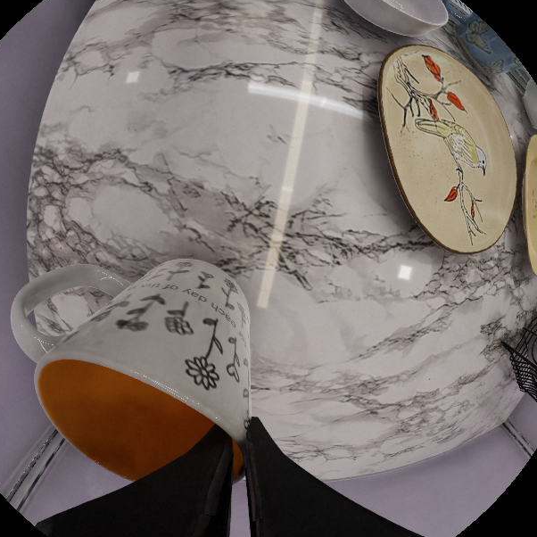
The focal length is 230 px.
if the hand moves 3 cm straight ahead, does it still fall short of the beige plate at column 461, row 185
yes
Give the two-axis move, ignoring depth, that centers the gripper on the beige plate at column 461, row 185. Tell me briefly.
19.5 cm right and 13.5 cm up.
